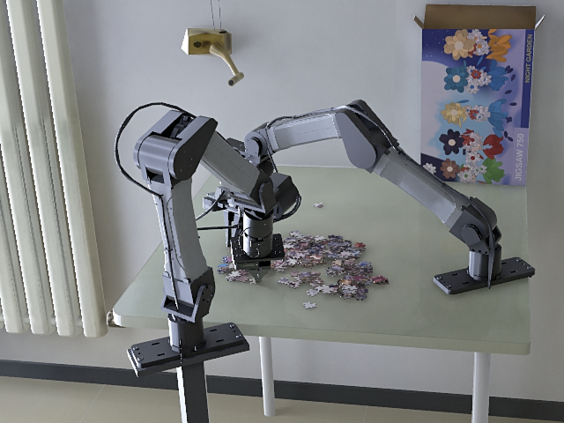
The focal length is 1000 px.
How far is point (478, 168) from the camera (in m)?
2.451
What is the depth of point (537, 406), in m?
2.770
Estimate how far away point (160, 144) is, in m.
1.650
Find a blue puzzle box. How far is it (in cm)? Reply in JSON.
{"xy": [458, 141], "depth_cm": 243.8}
